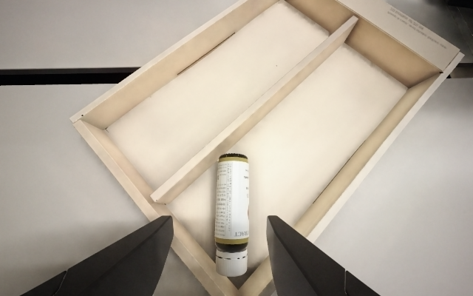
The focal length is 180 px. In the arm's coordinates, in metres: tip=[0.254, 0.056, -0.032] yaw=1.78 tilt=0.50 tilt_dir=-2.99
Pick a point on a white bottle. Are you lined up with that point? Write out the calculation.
White bottle: pixel (229, 218)
Spot straight below the gripper: (223, 217)
Gap right in the image ≈ 0.004 m
Gap up in the image ≈ 0.000 m
Image right, in the arm's axes = (cos(yaw), sin(yaw)) = (cos(1.78), sin(1.78)) = (-0.208, 0.978)
Image up, in the arm's axes = (-sin(yaw), cos(yaw)) = (-0.978, -0.208)
Move = gap right × image right + gap up × image up = 0.004 × (-0.208, 0.978) + 0.000 × (-0.978, -0.208) = (-0.001, 0.004) m
Goal = tip + move = (0.254, 0.056) + (-0.001, 0.004) = (0.253, 0.060) m
Length of the move = √((-0.001)² + 0.004²) = 0.004 m
Lined up (within 0.02 m)? 0.004 < 0.02, so yes
